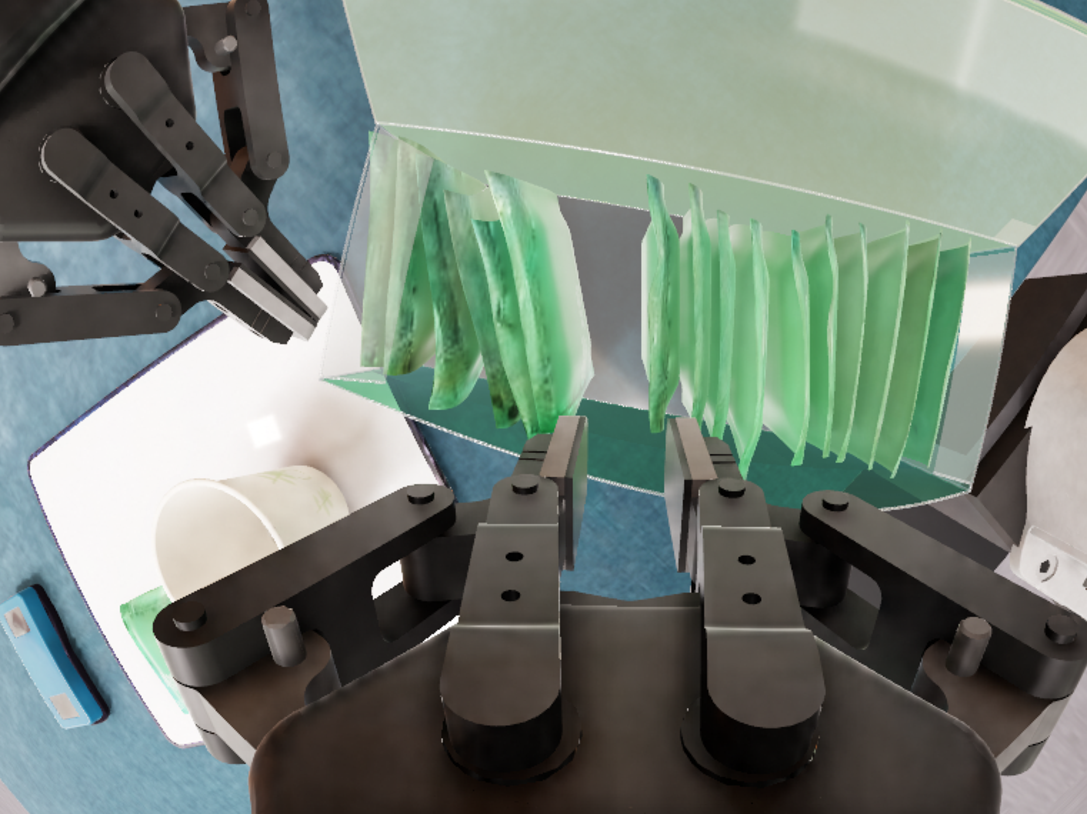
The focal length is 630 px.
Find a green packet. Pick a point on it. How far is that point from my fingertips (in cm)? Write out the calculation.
Where the fingertips would meet: at (626, 464), depth ≈ 15.1 cm
Green packet: at (654, 359), depth ≈ 21.2 cm
Forward = object depth − fingertip depth = 21.2 − 15.1 = 6.1 cm
Right of the fingertips ≈ 1.2 cm
Down from the fingertips ≈ -2.3 cm
Straight-line distance = √(forward² + right² + down²) = √(6.1² + 1.2² + (-2.3)²) = 6.6 cm
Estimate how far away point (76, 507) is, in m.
0.298
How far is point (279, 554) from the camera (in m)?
0.085
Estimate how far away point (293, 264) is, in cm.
18.7
